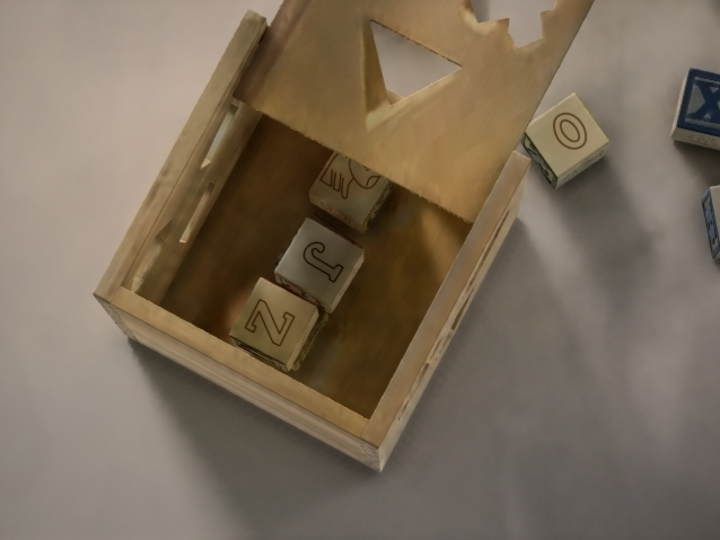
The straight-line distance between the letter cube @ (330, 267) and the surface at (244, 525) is 14 centimetres.
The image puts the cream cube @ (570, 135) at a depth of 131 centimetres.
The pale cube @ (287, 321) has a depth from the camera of 126 centimetres.
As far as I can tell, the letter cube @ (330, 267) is 126 centimetres from the camera.
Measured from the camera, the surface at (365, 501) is 132 centimetres away.
